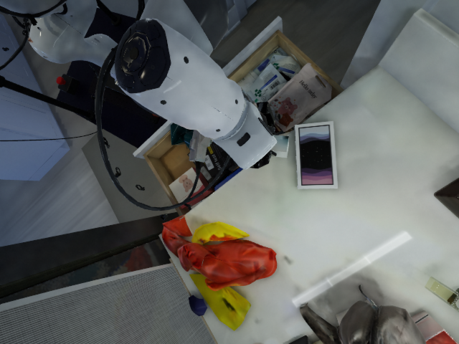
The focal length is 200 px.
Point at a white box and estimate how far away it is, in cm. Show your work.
Position in the image: (310, 158)
Edges: (314, 122), (317, 188)
Size in the image = √((317 − 314)² + (188 − 122)²) = 66 px
Actual size ≈ 17.6 cm
Depth = focal length × actual size / size in the image = 200 × 17.6 / 66 = 53.3 cm
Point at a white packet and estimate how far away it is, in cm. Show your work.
Position in the image: (292, 69)
Edges: (281, 72), (288, 55)
Size in the image = √((288 − 281)² + (72 − 55)²) = 18 px
Actual size ≈ 6.8 cm
Depth = focal length × actual size / size in the image = 200 × 6.8 / 18 = 75.6 cm
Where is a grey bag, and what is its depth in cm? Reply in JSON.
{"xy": [376, 325], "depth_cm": 36.9}
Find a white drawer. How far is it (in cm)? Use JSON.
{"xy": [270, 33], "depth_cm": 72.1}
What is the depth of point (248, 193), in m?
0.588
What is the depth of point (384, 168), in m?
0.494
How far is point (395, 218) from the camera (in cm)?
47.7
